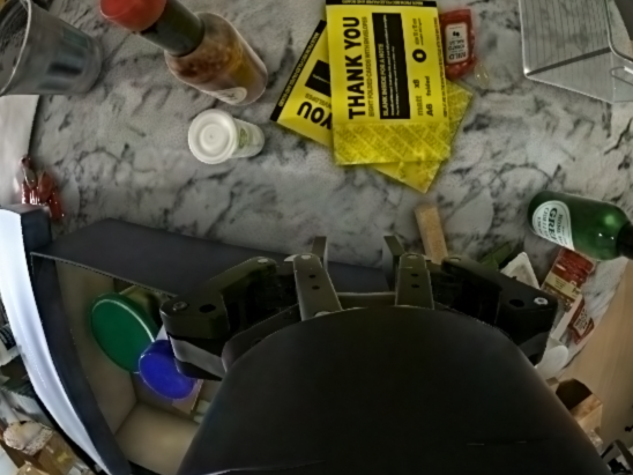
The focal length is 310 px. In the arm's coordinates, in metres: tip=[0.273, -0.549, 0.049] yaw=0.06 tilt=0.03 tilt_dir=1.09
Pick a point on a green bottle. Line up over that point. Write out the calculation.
Green bottle: pixel (548, 209)
Spot straight below the gripper: (349, 218)
Gap right in the image ≈ 0.180 m
Gap up in the image ≈ 0.013 m
Image right, in the arm's axes = (cos(yaw), sin(yaw)) = (cos(0.06), sin(0.06)) = (0.998, 0.060)
Image up, in the arm's axes = (-sin(yaw), cos(yaw)) = (-0.060, 0.998)
Move = gap right × image right + gap up × image up = 0.180 × (0.998, 0.060) + 0.013 × (-0.060, 0.998) = (0.179, 0.024) m
New position = tip + move = (0.273, -0.549) + (0.179, 0.024) = (0.452, -0.525) m
Length of the move = √(0.179² + 0.024²) = 0.181 m
Already lined up (within 0.02 m)? 0.181 ≥ 0.02, so no
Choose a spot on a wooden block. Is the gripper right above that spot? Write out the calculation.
Wooden block: pixel (431, 228)
Spot straight below the gripper: (349, 218)
Gap right in the image ≈ 0.068 m
Gap up in the image ≈ -0.004 m
Image right, in the arm's axes = (cos(yaw), sin(yaw)) = (cos(0.06), sin(0.06)) = (0.998, 0.060)
Image up, in the arm's axes = (-sin(yaw), cos(yaw)) = (-0.060, 0.998)
Move = gap right × image right + gap up × image up = 0.068 × (0.998, 0.060) + (-0.004) × (-0.060, 0.998) = (0.068, 0.000) m
New position = tip + move = (0.273, -0.549) + (0.068, 0.000) = (0.341, -0.549) m
Length of the move = √(0.068² + 0.000²) = 0.068 m
Lined up (within 0.02 m)? 0.068 ≥ 0.02, so no
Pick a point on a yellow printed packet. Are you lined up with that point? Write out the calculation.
Yellow printed packet: pixel (404, 60)
Spot straight below the gripper: (349, 218)
Gap right in the image ≈ 0.048 m
Gap up in the image ≈ 0.140 m
Image right, in the arm's axes = (cos(yaw), sin(yaw)) = (cos(0.06), sin(0.06)) = (0.998, 0.060)
Image up, in the arm's axes = (-sin(yaw), cos(yaw)) = (-0.060, 0.998)
Move = gap right × image right + gap up × image up = 0.048 × (0.998, 0.060) + 0.140 × (-0.060, 0.998) = (0.040, 0.143) m
New position = tip + move = (0.273, -0.549) + (0.040, 0.143) = (0.313, -0.406) m
Length of the move = √(0.040² + 0.143²) = 0.148 m
Lined up (within 0.02 m)? 0.148 ≥ 0.02, so no
